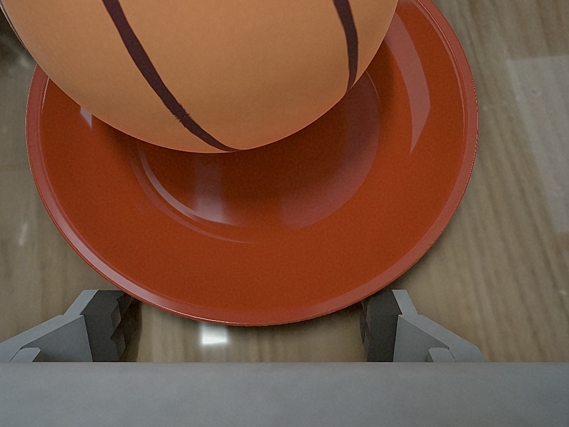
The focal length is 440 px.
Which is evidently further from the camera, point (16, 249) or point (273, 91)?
point (16, 249)

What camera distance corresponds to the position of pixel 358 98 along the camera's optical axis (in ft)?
0.60

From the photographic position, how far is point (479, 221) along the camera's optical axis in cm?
17.1

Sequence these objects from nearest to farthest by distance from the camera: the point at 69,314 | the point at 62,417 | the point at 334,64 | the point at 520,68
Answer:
1. the point at 62,417
2. the point at 334,64
3. the point at 69,314
4. the point at 520,68

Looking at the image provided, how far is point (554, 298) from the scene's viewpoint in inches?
6.41

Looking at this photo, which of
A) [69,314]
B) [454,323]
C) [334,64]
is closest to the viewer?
[334,64]

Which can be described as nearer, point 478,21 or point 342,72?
point 342,72

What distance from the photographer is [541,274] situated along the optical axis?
0.542ft

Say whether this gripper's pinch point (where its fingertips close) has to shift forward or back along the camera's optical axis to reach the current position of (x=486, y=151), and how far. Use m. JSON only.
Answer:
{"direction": "forward", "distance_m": 0.024}

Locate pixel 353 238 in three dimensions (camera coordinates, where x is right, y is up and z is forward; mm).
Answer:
(25, -9, 159)

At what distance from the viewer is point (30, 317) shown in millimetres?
157

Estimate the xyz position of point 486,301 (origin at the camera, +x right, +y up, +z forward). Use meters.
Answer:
(0.074, -0.032, 0.162)

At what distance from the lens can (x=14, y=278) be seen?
0.16 metres

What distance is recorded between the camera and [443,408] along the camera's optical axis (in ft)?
0.29

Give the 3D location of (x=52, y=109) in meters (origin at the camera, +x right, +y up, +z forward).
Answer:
(-0.085, 0.038, 0.161)

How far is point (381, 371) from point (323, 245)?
66mm

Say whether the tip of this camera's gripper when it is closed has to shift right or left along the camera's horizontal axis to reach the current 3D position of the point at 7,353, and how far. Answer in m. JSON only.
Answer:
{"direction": "left", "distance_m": 0.060}

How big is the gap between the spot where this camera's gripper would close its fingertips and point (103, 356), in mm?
49

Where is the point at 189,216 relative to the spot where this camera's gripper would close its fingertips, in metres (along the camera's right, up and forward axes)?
(-0.022, 0.031, 0.010)

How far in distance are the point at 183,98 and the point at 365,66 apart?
0.179ft

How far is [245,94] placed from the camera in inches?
4.07

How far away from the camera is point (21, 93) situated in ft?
0.60

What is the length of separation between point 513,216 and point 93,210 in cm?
15.7

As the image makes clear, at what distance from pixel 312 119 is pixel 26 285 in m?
0.12

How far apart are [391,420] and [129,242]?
104 millimetres
